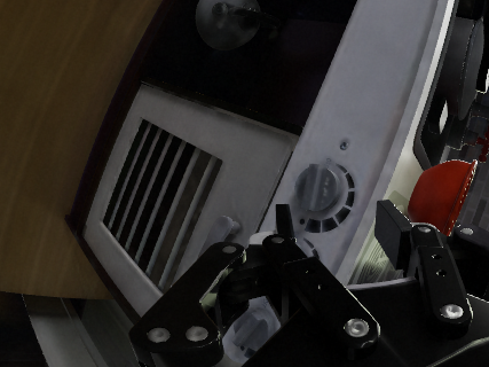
Prompt: How far from the tips of my gripper is the red bowl seen at x=451, y=182?
Response: About 170 millimeters

Prompt: Sideways, where's the surface at x=474, y=218 compared to the fingertips?
Response: Right: 272 millimeters

Prompt: How far does the surface at x=136, y=221 sit from the gripper fingertips?
Response: About 346 millimeters

Prompt: How far should you strafe to line up with the surface at x=210, y=226?
Response: Left: 98 millimeters

Prompt: Estimate the vertical offset, in the end effector's frame, from the end-effector axis to the surface at x=474, y=218.
Response: Down: 121 millimeters

Prompt: Determine if the end effector, advanced 360 millimeters along its pointing direction, would still be short of the surface at x=474, y=218. Yes or no?
Response: No

